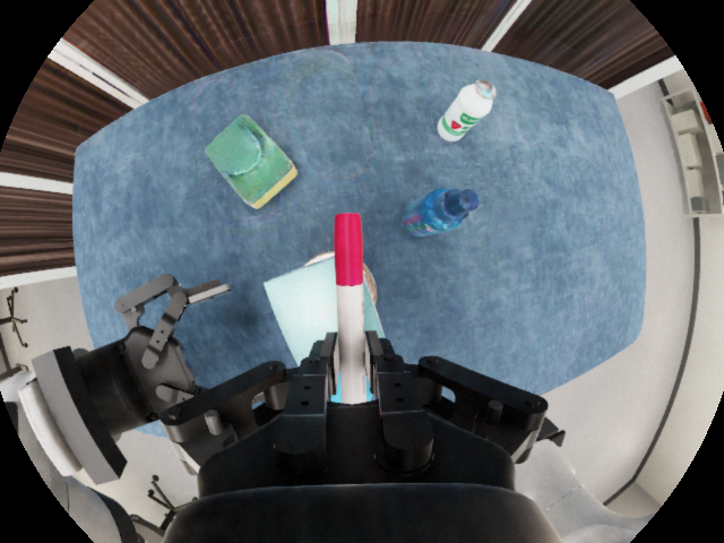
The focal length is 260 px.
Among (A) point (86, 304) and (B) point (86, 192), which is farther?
(A) point (86, 304)

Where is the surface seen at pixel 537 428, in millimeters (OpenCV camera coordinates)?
(57, 51, 61)

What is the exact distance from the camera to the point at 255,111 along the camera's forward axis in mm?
293

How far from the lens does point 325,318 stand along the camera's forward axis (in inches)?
7.33

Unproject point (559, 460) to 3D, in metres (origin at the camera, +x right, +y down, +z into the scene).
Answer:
(0.375, 0.360, 0.304)

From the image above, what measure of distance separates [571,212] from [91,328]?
35.49 inches

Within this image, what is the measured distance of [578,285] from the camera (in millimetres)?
336

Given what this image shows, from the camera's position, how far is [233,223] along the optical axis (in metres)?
0.308

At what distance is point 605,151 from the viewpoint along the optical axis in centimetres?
31.5

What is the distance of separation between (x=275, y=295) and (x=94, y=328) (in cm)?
48.5

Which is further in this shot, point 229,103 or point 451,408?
point 229,103

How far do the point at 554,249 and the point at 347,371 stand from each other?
368 mm

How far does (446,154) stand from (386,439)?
13.30 inches

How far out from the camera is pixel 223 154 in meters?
0.267

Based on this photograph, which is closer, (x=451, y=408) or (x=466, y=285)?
(x=451, y=408)

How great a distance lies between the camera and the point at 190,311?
0.317m

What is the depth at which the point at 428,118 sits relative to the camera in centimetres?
30.3
